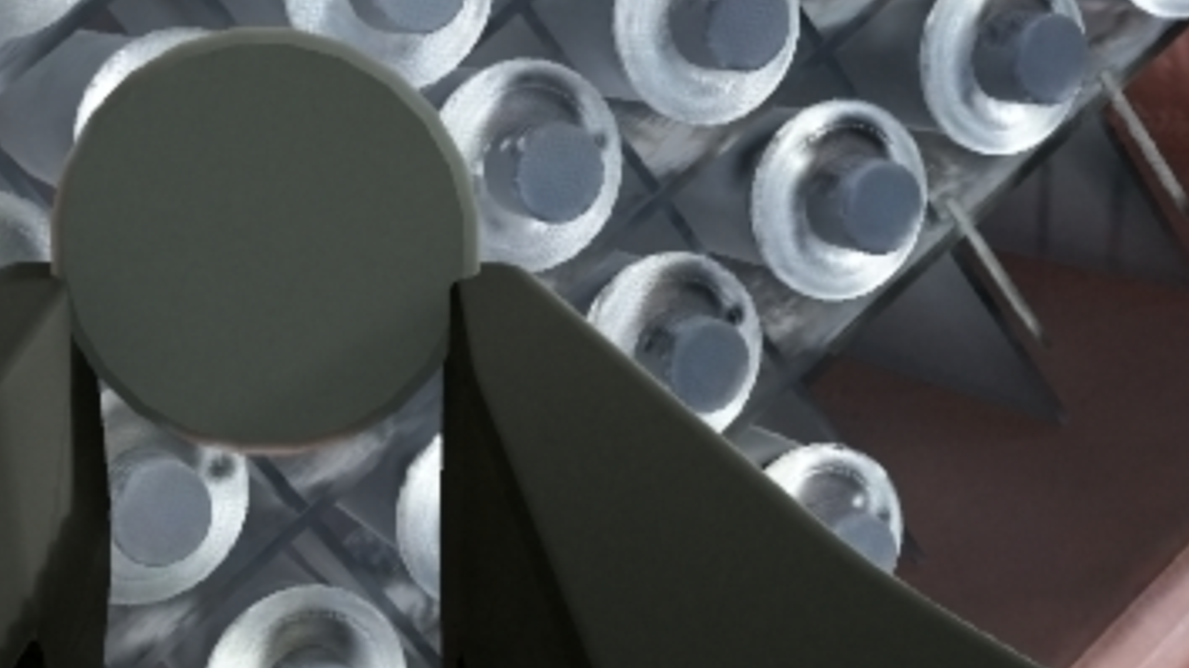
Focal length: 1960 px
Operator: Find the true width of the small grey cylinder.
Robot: ~1.5 cm
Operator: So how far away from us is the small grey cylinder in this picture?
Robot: ~6.8 cm
